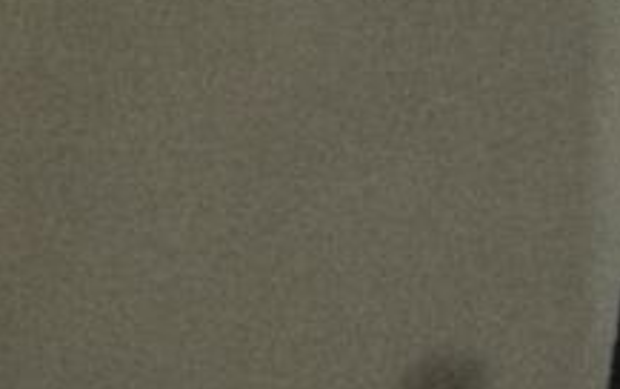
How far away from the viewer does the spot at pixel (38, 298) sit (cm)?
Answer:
17.0 cm
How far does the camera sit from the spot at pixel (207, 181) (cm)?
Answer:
16.5 cm
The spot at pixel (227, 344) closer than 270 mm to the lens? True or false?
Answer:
True
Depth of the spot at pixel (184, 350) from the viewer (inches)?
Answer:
6.9 in
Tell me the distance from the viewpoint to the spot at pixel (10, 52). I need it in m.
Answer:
0.156 m
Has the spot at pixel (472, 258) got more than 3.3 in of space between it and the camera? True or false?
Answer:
True
